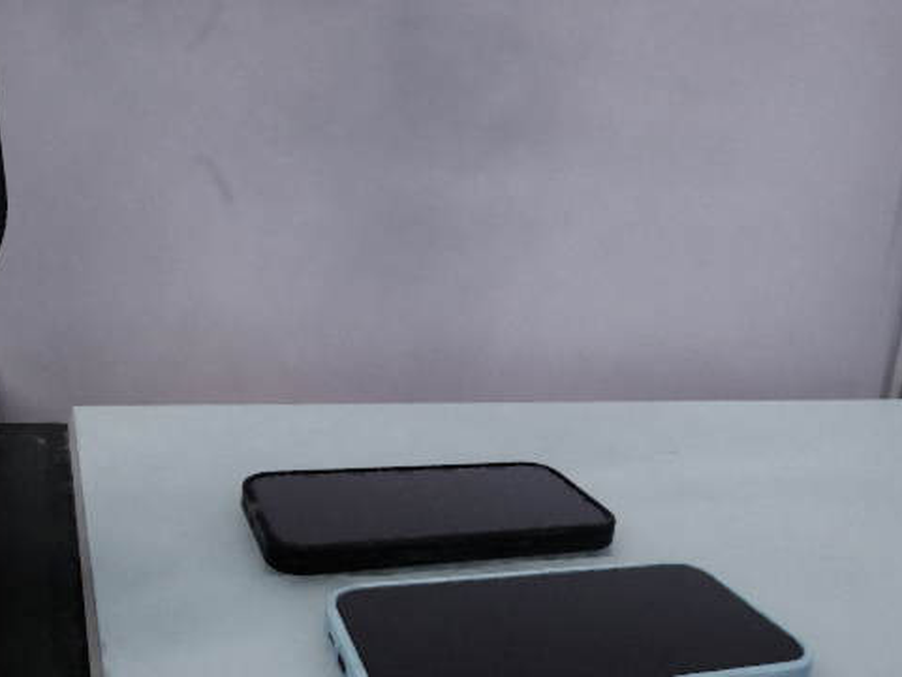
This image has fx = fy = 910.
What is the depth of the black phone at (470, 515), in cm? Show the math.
True size ≈ 15.5 cm
Opposite edges: (250, 524), (608, 510)
Size in the image = √((608 - 250)² + (524 - 510)²) = 358 px
Distance = focal length × true size / size in the image = 910 × 15.5 / 358 = 39.4 cm
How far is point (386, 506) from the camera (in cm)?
37.5
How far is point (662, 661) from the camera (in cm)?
28.0
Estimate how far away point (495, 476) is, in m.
0.42
